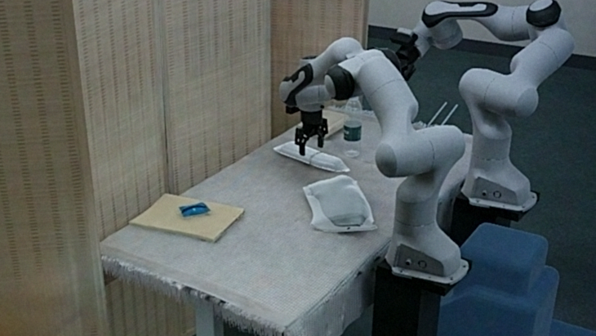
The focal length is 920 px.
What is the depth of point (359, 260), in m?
2.62
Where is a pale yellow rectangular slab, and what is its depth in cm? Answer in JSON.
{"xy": [167, 213], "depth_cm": 290.1}
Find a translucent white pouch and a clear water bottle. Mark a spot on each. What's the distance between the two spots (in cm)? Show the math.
Translucent white pouch: at (330, 200), depth ≈ 281.6 cm
Clear water bottle: at (355, 150), depth ≈ 321.2 cm
Offset across the image ≈ 25.2 cm
Depth offset = 321.2 - 281.6 = 39.6 cm
Distance = √(offset across the image² + depth offset²) = √(25.2² + 39.6²) = 46.9 cm
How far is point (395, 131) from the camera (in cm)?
236.5
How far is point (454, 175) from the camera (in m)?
3.06
